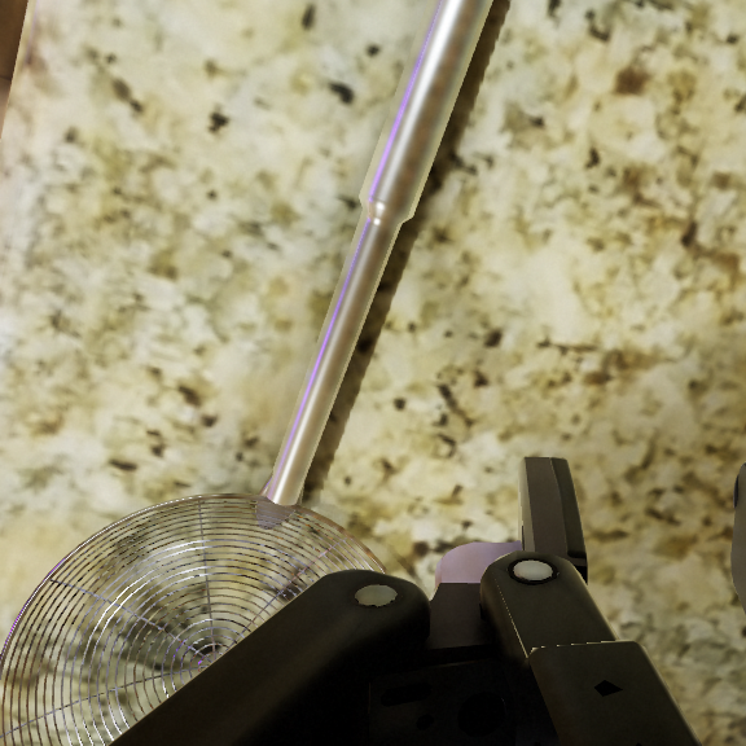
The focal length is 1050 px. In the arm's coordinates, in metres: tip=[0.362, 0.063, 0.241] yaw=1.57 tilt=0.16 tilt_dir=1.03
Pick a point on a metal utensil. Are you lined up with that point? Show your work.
Metal utensil: at (426, 114)
Where the gripper would land: (476, 221)
Gap right in the picture ≈ -0.019 m
Gap up in the picture ≈ 0.037 m
Picture right, in the arm's axes = (cos(yaw), sin(yaw)) = (cos(1.57), sin(1.57)) = (0.001, 1.000)
Picture up, in the arm's axes = (-sin(yaw), cos(yaw)) = (-1.000, 0.001)
Move = gap right · picture right + gap up · picture up = -0.019 · (0.001, 1.000) + 0.037 · (-1.000, 0.001) = (-0.037, -0.019) m
Target = tip + move = (0.362, 0.063) + (-0.037, -0.019) = (0.325, 0.044) m
Length of the move = √((-0.037)² + (-0.019)²) = 0.042 m
Lined up (within 0.02 m)? 0.042 ≥ 0.02, so no
